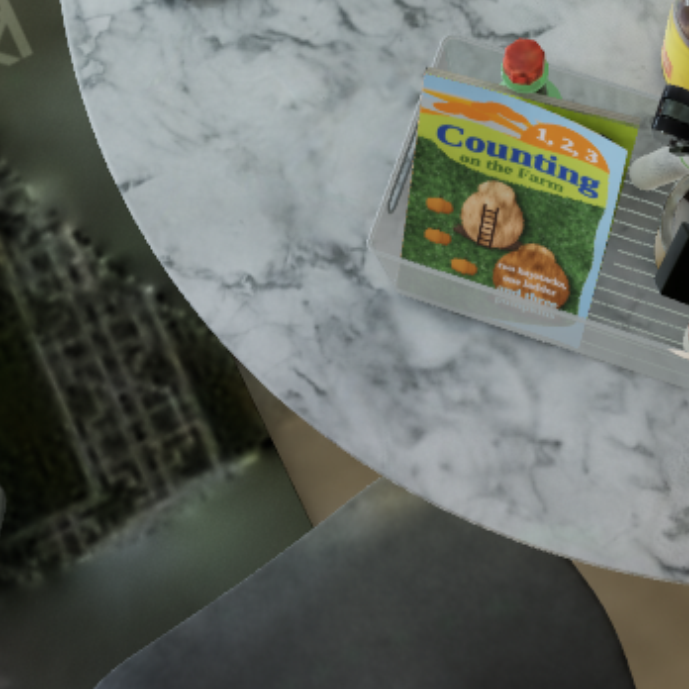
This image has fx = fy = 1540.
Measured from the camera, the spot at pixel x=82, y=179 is 1.9 m away.
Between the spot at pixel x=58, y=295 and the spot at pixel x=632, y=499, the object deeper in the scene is the spot at pixel x=58, y=295.
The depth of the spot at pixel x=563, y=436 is 1.0 m.
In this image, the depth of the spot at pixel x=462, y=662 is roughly 1.3 m.
